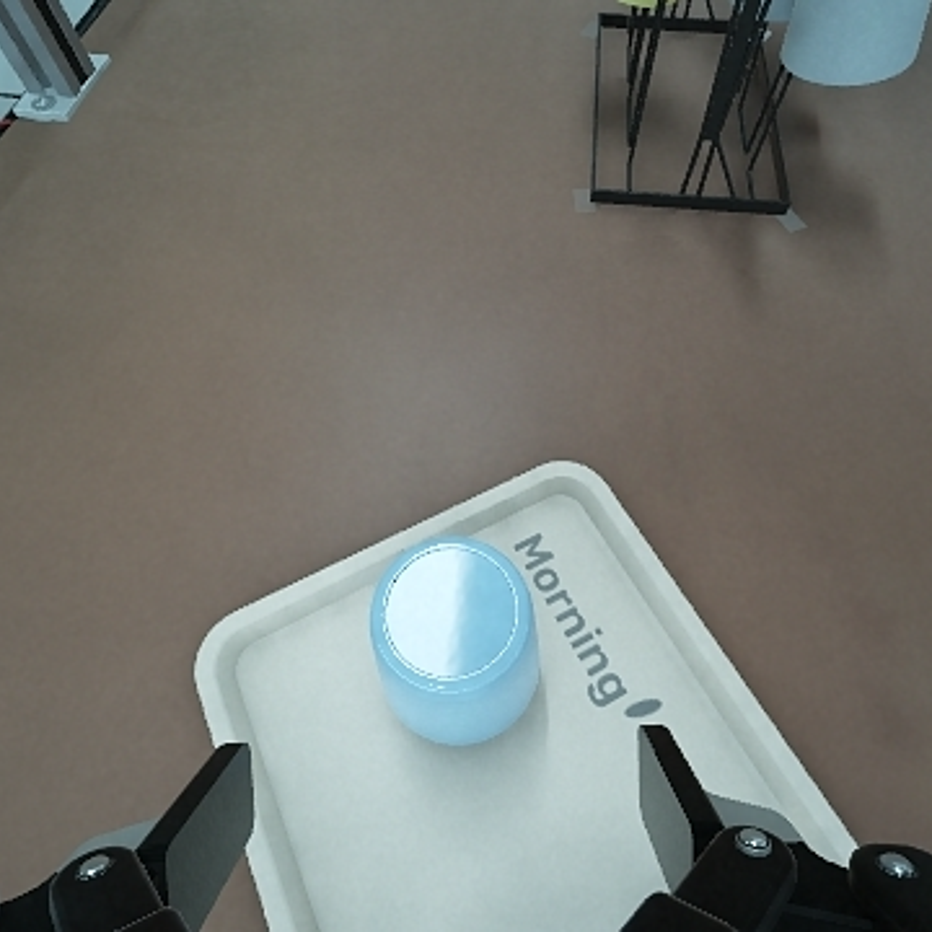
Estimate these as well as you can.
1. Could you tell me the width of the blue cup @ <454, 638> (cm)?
Around 5.6 centimeters, I'd say.
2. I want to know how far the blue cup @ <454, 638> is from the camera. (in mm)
I'd say 220 millimeters.
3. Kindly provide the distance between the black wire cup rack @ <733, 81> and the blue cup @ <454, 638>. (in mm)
I'd say 354 millimeters.
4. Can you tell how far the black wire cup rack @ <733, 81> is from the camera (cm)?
The camera is 36.8 centimeters from the black wire cup rack @ <733, 81>.
